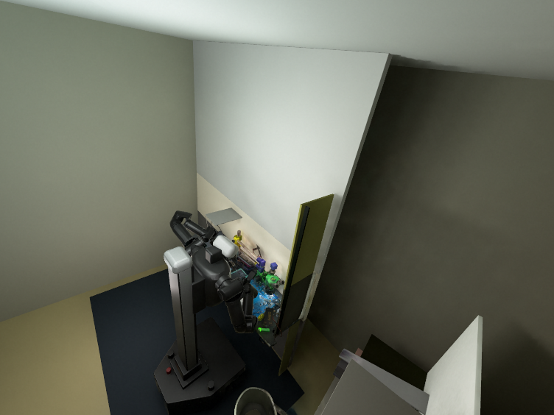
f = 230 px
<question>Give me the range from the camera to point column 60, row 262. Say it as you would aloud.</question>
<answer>eight feet</answer>
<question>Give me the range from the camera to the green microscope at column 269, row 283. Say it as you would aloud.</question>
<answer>six feet</answer>
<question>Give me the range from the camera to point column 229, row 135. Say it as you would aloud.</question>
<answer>seven feet</answer>
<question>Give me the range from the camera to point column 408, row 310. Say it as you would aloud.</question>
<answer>six feet</answer>
